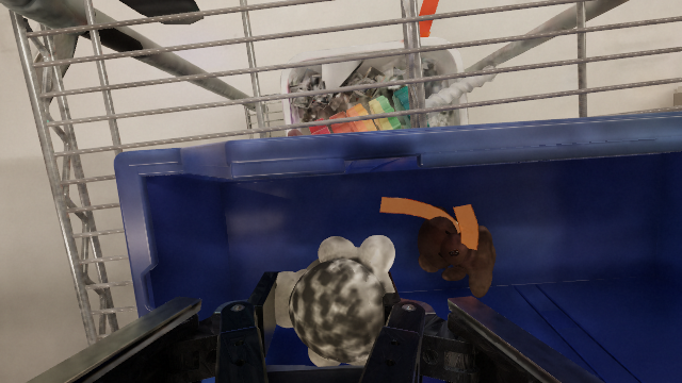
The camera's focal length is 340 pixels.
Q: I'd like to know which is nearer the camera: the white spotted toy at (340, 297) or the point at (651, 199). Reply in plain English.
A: It looks like the white spotted toy at (340, 297) is nearer.
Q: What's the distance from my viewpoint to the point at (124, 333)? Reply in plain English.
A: I'd say 9.7 cm.
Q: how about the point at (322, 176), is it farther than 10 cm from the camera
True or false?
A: True.
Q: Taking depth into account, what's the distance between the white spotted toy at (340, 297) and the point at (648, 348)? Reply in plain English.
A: About 18.1 cm.
